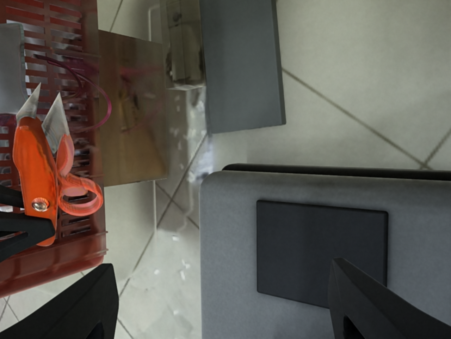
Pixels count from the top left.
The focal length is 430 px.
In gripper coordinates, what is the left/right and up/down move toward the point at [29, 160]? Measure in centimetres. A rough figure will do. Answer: left: 11, then down: 3
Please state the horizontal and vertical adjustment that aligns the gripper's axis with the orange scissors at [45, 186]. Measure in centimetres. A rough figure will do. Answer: left: 11, then down: 5
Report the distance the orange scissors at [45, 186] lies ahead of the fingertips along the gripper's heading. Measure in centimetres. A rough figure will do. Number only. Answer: 14
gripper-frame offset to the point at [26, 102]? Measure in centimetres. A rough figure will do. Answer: left: 10, then up: 1, then forward: 13
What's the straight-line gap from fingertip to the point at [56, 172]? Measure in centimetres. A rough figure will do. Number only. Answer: 18
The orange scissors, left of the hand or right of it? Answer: left
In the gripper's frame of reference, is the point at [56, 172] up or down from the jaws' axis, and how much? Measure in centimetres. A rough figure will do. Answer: down: 4
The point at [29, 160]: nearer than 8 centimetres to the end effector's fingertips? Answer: no
